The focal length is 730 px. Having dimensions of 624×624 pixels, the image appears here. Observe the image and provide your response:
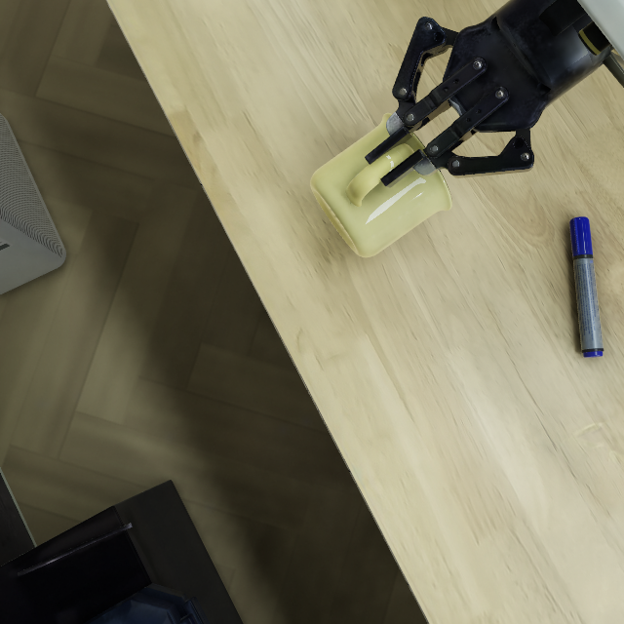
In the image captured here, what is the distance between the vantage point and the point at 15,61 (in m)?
1.428

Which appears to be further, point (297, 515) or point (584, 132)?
point (297, 515)

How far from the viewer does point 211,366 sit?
134.4 cm

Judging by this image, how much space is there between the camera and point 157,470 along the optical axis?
51.86 inches

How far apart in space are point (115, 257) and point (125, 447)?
0.353 meters

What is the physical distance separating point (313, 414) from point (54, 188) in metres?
0.657

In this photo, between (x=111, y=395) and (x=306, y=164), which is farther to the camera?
(x=111, y=395)

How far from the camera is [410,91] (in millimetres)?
520

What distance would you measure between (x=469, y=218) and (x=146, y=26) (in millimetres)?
361

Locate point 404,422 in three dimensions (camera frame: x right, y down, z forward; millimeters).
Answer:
(83, 99, 652)

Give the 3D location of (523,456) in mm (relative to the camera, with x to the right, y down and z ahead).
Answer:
(189, 129, 649)

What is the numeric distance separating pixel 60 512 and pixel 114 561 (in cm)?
44.2

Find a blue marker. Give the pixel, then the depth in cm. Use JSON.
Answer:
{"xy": [585, 280], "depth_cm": 65.4}

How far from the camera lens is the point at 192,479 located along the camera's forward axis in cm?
131.5

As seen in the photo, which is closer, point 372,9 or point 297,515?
point 372,9

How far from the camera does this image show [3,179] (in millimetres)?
1159

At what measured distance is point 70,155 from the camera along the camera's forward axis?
1401 mm

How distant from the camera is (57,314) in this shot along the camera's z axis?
1.357 metres
